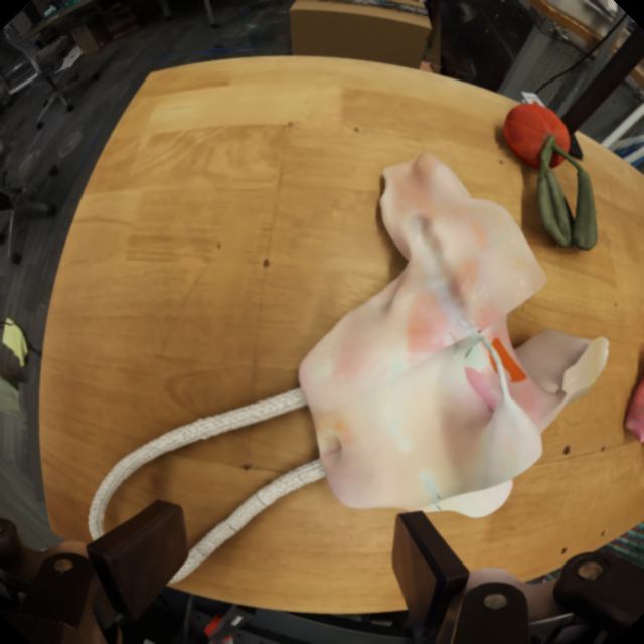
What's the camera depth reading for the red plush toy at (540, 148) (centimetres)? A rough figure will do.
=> 21cm
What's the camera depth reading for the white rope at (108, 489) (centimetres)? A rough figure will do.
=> 16cm
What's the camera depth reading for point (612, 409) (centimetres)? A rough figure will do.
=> 21cm
